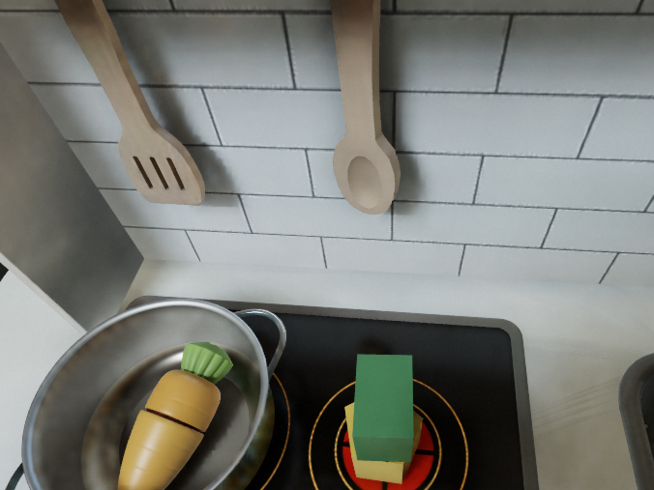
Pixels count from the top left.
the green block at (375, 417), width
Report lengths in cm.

around 2.6cm

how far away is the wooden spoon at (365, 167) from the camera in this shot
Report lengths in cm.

around 24.5cm

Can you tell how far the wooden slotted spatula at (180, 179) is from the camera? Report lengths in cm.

around 26.6cm

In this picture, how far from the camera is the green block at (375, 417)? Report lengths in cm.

around 20.1cm

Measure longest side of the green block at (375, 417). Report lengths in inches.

around 2.0in

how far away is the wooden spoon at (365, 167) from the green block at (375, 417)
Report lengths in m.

around 0.126m

